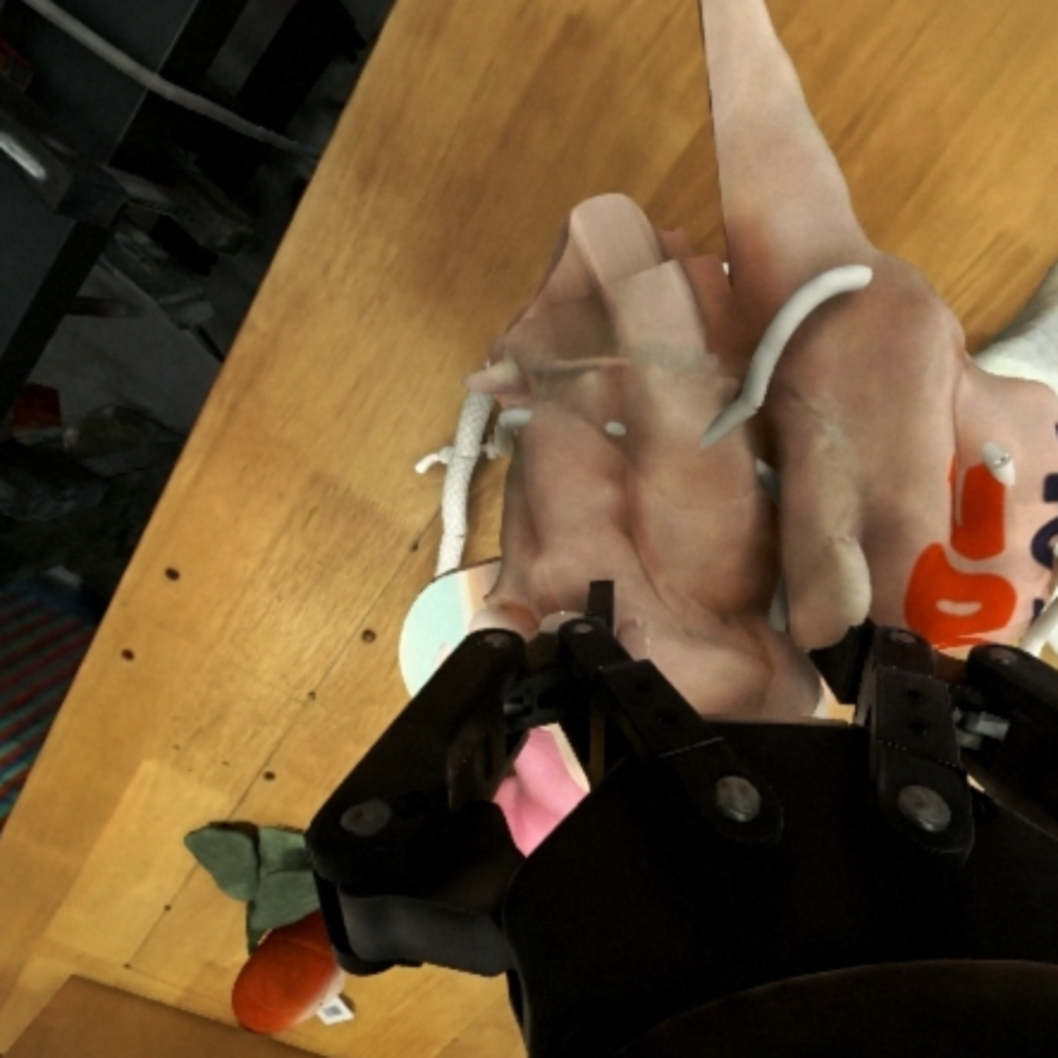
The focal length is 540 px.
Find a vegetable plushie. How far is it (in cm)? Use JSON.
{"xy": [259, 994], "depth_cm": 40.8}
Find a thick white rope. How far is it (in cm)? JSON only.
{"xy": [454, 478], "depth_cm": 29.7}
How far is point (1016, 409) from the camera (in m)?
0.132
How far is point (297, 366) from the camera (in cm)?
30.6
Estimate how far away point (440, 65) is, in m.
0.255
